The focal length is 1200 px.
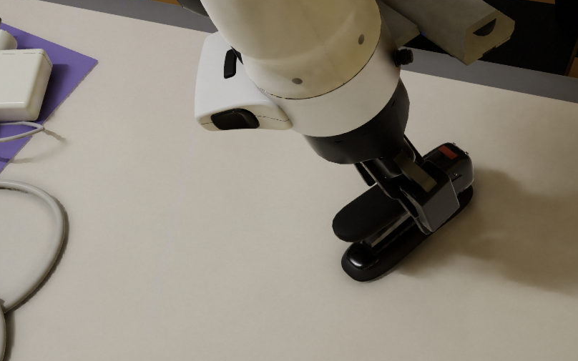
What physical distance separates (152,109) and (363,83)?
393 millimetres

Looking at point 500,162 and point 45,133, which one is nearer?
point 500,162

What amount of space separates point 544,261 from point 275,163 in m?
0.239

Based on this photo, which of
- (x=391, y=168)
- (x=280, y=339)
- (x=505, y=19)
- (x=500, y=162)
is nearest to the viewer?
(x=505, y=19)

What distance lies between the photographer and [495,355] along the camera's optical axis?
0.849 meters

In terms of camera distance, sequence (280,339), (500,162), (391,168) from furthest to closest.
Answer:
(500,162), (280,339), (391,168)

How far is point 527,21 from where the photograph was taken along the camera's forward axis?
5.972 ft

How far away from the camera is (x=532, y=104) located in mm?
982

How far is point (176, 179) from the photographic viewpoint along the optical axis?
1006 millimetres

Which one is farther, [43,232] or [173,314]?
[43,232]

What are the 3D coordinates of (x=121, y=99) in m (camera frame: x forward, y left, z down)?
(1.076, 0.150, -0.073)

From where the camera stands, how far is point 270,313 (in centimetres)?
90.7

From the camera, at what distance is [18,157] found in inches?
41.60

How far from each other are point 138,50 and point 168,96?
7.1 cm

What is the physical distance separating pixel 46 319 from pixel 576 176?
1.409 feet

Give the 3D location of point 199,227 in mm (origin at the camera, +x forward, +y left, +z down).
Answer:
(970, 72, 38)

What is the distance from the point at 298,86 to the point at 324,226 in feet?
0.890

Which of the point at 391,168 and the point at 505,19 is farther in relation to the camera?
the point at 391,168

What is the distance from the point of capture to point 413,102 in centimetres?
100.8

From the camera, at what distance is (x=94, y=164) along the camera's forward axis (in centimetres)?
103.4

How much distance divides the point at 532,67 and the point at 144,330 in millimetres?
1005

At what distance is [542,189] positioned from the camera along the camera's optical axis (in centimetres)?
92.9

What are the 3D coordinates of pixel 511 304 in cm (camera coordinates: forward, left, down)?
(87.2, -16.2, 9.0)
